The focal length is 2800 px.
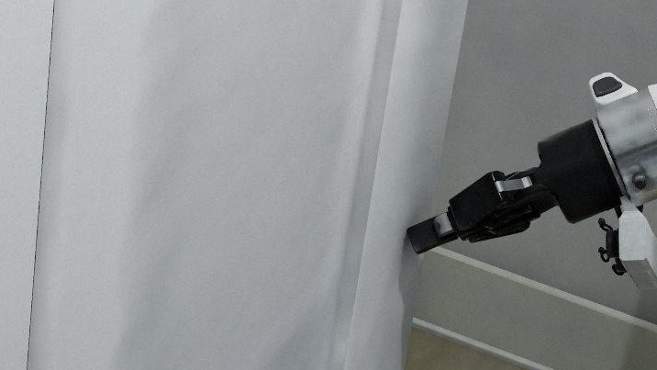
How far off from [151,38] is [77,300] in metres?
0.180

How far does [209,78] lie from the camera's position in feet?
6.081

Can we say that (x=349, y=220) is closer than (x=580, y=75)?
Yes

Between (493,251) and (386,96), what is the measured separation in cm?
192.8

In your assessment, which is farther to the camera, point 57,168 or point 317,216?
point 317,216

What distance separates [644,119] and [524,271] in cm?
181.4

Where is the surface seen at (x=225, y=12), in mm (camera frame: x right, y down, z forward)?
(-68, -113, 1836)

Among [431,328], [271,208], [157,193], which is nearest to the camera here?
[157,193]

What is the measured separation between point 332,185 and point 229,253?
163 mm

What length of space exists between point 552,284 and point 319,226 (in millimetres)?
1947

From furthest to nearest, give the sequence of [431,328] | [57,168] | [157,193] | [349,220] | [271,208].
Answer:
1. [431,328]
2. [349,220]
3. [271,208]
4. [157,193]
5. [57,168]

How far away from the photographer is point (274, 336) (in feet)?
7.053

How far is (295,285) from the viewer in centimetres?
214.7

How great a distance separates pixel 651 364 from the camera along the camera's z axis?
4.038m

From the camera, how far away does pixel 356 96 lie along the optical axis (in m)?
2.115

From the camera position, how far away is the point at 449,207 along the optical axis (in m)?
2.320

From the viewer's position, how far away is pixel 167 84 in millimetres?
1797

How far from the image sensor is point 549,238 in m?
4.026

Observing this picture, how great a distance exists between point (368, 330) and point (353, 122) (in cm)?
26.7

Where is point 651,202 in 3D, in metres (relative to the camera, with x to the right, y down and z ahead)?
(0.452, 0.024, 3.924)

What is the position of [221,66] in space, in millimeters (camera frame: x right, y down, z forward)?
(-71, -79, 1864)

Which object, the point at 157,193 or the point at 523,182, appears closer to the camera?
the point at 157,193

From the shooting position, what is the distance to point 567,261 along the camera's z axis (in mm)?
4032
